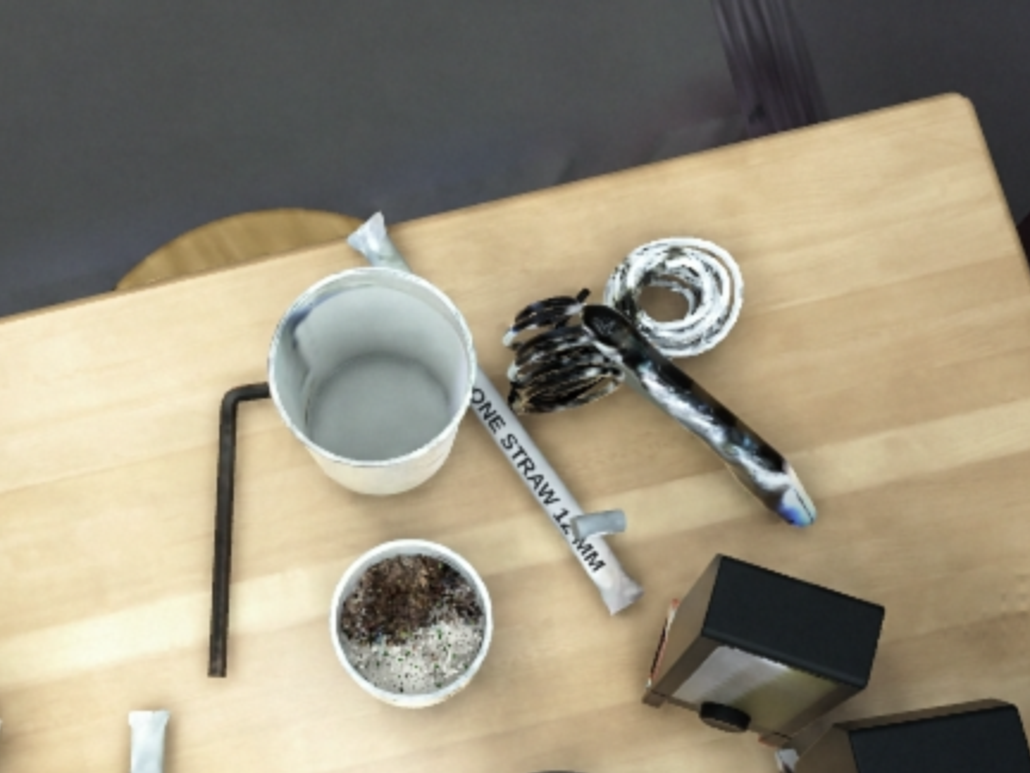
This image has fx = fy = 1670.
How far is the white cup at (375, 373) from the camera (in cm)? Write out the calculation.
Physical size ≈ 10.8 cm
Edge pixels: (298, 296), (450, 448)
Apparent size = √((450 − 298)² + (448 − 296)²) = 215 px
Depth = focal length × physical size ÷ apparent size = 1670 × 10.8 ÷ 215 = 83.9 cm
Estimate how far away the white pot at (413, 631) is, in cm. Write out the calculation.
Physical size ≈ 8.0 cm
Edge pixels: (353, 563), (469, 679)
Apparent size = √((469 − 353)² + (679 − 563)²) = 164 px
Depth = focal length × physical size ÷ apparent size = 1670 × 8.0 ÷ 164 = 81.5 cm
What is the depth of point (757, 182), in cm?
91.3
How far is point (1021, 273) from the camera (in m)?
0.890
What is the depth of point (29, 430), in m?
0.910
